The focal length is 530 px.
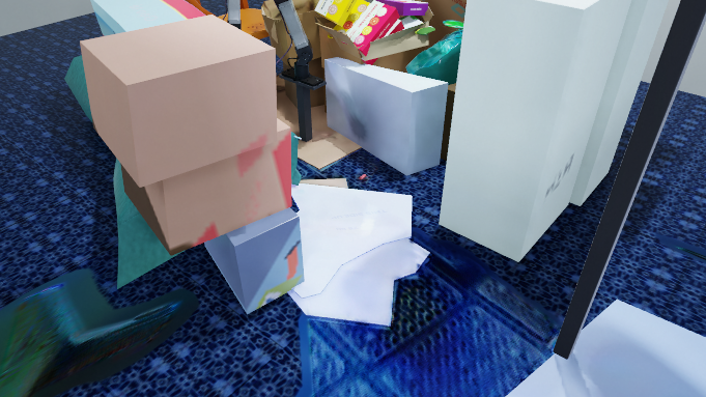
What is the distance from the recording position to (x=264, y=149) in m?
1.483

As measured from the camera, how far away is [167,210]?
4.509 ft

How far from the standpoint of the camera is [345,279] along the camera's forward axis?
1.735m

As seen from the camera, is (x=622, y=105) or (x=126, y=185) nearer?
(x=126, y=185)

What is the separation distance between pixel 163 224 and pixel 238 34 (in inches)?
21.85

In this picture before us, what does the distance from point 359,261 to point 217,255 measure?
1.563 feet

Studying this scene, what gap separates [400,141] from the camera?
7.133ft

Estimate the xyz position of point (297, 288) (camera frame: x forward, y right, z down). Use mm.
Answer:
(1695, -181, 292)

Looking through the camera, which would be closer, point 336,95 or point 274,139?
point 274,139

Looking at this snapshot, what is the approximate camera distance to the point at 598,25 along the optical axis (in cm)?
144.1

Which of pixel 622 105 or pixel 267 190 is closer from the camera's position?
pixel 267 190

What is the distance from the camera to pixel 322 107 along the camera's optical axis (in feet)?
8.988

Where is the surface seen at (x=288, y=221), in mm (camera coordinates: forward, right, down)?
(1541, -189, 67)

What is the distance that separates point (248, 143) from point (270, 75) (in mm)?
187

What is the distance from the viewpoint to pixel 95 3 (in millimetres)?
2377

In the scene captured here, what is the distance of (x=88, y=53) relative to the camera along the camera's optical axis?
4.467 feet

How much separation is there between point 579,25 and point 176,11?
1.573m
